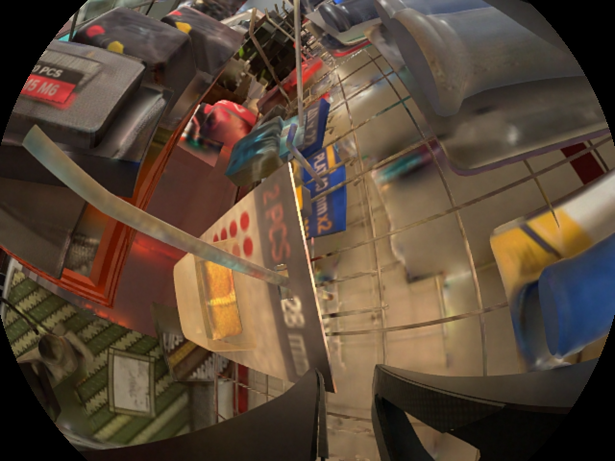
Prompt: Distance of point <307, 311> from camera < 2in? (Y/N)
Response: N

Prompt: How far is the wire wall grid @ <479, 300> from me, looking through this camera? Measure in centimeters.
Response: 7cm

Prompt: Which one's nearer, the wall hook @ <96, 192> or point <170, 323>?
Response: the wall hook @ <96, 192>

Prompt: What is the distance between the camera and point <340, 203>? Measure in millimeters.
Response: 145mm

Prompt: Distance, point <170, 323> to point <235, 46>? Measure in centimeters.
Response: 35cm

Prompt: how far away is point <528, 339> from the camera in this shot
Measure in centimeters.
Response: 4cm

